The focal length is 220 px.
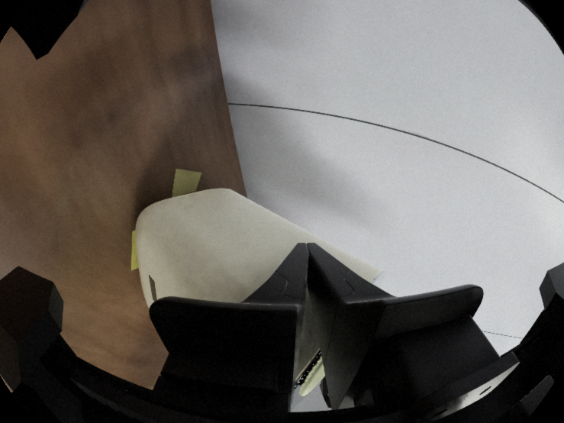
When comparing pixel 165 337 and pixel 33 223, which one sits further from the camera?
pixel 33 223

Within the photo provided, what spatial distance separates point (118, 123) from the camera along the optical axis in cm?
13.3

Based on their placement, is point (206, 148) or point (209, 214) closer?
point (209, 214)

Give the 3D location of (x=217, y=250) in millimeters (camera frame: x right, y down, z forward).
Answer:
(-37, 23, 126)

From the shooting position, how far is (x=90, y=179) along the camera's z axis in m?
0.12

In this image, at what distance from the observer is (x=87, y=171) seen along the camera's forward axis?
0.12 meters

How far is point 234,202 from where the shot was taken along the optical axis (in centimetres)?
19.5

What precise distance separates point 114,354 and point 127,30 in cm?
31.4

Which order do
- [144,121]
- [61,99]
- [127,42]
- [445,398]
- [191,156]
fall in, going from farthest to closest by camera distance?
[191,156], [144,121], [127,42], [61,99], [445,398]

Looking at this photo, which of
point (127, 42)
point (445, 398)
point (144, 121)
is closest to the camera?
point (445, 398)

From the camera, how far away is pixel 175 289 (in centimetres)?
12.2

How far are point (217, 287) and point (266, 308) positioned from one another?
0.09 m

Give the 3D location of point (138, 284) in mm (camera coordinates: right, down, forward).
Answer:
(-151, 77, 194)

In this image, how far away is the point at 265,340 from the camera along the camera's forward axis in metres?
0.04

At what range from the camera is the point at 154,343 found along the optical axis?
229mm

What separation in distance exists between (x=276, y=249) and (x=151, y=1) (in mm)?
223

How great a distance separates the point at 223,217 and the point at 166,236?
0.145 ft

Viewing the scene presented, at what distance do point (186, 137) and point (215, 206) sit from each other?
0.09 metres

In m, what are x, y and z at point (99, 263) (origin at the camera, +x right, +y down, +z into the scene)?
(-0.158, 0.045, 0.146)

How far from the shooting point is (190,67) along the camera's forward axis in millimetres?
174

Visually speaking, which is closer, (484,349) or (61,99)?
(484,349)

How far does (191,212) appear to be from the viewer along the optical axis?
157mm

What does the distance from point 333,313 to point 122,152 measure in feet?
0.60
